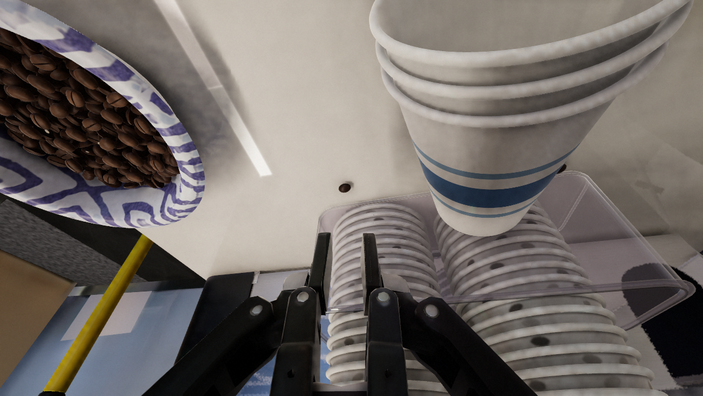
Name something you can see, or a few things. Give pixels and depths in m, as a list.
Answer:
- stanchion (135, 260): 1.232 m
- stack paper cups (499, 185): 0.113 m
- coffee bean (27, 94): 0.142 m

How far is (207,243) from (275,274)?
0.278ft

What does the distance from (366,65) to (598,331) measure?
7.52 inches

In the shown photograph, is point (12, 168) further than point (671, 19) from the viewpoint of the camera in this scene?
Yes

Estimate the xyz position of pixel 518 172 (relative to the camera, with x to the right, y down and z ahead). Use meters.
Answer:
(0.066, -0.010, 0.104)

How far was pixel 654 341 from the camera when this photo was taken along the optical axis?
0.691 ft

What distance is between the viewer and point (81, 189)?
19.4 centimetres

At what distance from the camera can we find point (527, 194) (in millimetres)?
124

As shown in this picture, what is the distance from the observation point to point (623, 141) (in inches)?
7.30

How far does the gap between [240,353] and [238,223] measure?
0.554 feet

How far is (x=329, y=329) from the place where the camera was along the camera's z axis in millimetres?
195

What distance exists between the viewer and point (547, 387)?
0.132 metres

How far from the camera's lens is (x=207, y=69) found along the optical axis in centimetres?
15.1

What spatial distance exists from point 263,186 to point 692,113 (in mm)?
299

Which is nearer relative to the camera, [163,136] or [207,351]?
[207,351]

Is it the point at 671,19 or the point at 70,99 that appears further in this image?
the point at 70,99

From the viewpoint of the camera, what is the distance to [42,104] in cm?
15.0

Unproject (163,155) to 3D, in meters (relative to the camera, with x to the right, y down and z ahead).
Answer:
(-0.125, -0.028, 0.177)
